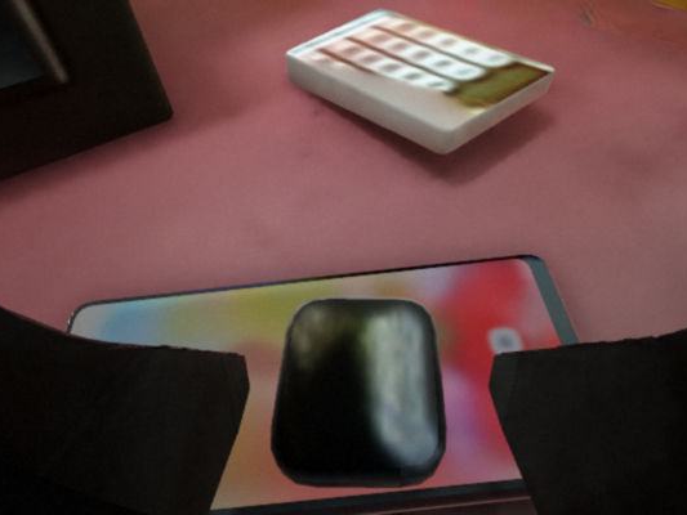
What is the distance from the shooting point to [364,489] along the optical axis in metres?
0.11

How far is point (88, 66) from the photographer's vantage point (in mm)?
190

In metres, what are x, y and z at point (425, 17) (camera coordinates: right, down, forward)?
(0.056, -0.161, 0.291)

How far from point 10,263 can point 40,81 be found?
75mm

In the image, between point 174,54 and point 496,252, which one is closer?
point 496,252

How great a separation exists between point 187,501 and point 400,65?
19.7 cm

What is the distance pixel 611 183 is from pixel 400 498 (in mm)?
157

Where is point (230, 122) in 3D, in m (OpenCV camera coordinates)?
(-0.057, -0.068, 0.224)

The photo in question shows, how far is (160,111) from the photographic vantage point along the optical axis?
220mm

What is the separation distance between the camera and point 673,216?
0.560 feet

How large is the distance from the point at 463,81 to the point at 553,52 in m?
0.11

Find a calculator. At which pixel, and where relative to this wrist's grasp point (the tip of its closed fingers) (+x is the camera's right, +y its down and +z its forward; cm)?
(420,86), offset (2.8, -9.9, 8.1)

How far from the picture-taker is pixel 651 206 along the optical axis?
17.5 centimetres

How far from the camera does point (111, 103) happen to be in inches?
8.07

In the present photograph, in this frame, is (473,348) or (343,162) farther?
(343,162)

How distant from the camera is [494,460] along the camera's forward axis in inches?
4.39

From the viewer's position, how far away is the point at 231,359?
0.10 meters

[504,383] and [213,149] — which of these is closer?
[504,383]
